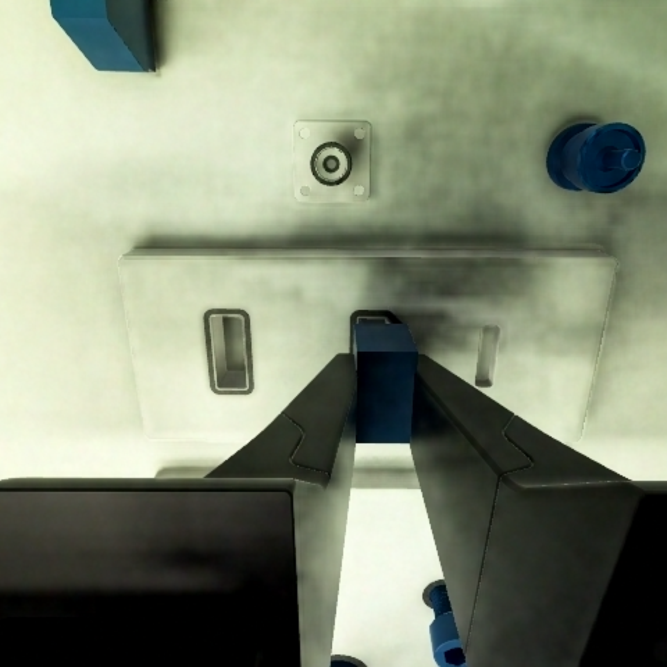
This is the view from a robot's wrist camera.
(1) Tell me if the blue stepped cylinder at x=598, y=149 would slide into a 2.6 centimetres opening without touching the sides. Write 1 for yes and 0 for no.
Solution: 1
